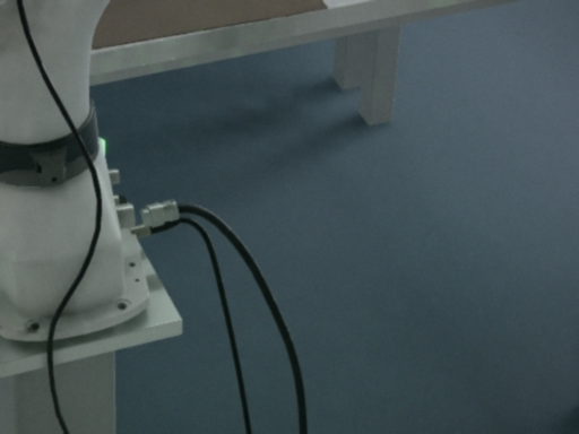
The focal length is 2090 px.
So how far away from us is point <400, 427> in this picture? 8.9ft
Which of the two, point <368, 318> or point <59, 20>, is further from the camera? Point <368, 318>
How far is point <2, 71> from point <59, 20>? 0.2ft
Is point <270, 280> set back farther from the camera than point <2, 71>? Yes
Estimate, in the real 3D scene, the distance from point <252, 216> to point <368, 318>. 0.9ft
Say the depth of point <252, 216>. 9.9ft
